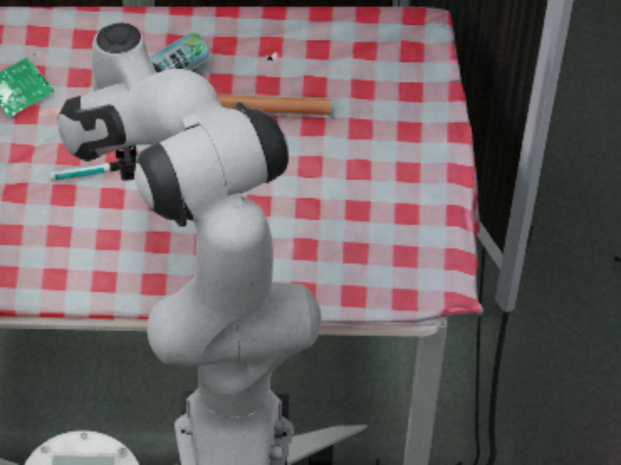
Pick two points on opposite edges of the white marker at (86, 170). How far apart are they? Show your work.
Real size: about 9.9 cm
Edges: (50, 176), (109, 167)
Apparent size = sqrt((109 - 50)^2 + (176 - 167)^2) = 60 px
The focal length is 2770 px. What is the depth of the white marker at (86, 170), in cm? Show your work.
Distance = focal length * real size / apparent size = 2770 * 9.9 / 60 = 457.1 cm
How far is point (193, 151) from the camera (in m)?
3.808
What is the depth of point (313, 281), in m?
4.526
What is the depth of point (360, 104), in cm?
470.4
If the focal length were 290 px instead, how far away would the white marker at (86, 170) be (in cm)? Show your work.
Distance = focal length * real size / apparent size = 290 * 9.9 / 60 = 47.9 cm
